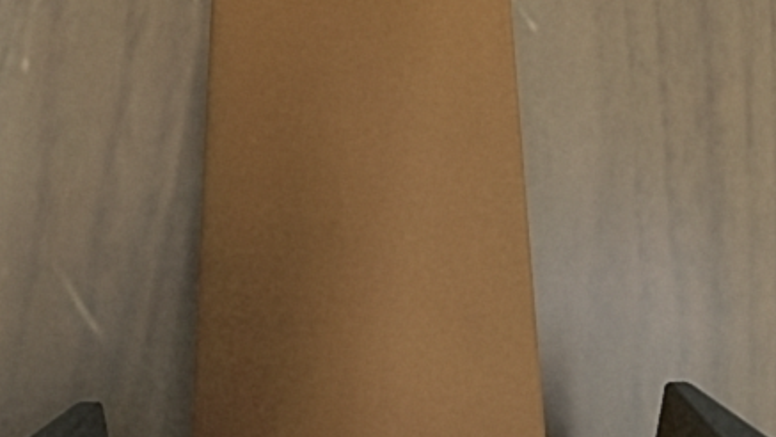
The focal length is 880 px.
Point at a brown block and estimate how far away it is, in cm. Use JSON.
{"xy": [338, 194], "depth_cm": 10.4}
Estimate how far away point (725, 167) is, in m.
0.16
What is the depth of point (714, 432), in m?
0.09
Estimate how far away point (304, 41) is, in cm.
11.1
